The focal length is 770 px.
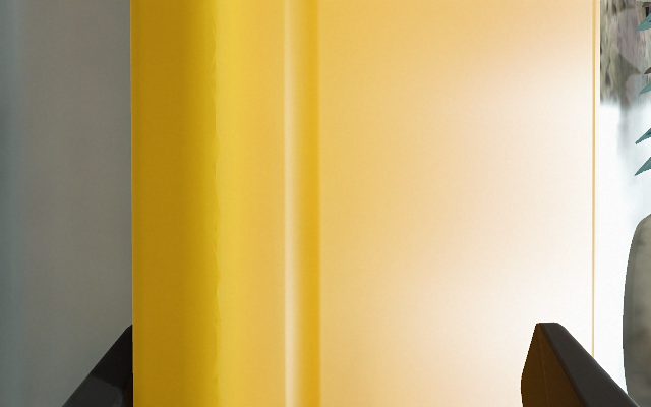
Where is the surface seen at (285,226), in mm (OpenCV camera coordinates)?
(-5, 3, 94)

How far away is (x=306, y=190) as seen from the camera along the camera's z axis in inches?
3.92

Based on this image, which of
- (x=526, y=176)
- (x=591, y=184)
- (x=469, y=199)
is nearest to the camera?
(x=469, y=199)

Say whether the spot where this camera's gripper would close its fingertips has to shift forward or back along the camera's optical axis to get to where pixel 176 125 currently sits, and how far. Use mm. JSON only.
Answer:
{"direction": "back", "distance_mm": 25}

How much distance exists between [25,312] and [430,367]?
0.242 ft

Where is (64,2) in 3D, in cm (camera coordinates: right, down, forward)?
(-3.6, -2.7, 10.4)

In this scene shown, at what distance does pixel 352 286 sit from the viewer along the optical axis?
111 millimetres

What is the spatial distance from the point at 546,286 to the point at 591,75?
0.396ft

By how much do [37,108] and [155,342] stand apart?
1.52 inches

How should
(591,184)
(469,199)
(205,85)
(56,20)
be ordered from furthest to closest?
(591,184)
(469,199)
(56,20)
(205,85)

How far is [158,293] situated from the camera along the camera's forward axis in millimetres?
82

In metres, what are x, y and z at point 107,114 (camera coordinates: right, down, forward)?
(-0.032, -0.013, 0.111)

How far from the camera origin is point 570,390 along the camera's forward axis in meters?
0.087

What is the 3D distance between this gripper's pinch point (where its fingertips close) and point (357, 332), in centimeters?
0.8

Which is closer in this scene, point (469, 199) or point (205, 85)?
point (205, 85)

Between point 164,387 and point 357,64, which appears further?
point 357,64

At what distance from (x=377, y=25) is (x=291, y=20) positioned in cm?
2.6

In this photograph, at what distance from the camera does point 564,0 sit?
261 mm

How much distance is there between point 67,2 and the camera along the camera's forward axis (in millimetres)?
105

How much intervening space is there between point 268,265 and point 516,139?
0.414 feet

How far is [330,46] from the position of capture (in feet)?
0.341

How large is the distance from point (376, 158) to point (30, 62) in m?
0.051

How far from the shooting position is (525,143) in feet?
0.688

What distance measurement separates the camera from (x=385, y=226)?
122mm

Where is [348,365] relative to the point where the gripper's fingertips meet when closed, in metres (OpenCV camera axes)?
(0.001, 0.003, 0.004)

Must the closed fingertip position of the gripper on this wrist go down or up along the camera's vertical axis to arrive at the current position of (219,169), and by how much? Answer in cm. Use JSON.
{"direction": "up", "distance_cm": 2.4}

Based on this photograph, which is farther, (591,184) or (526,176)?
(591,184)
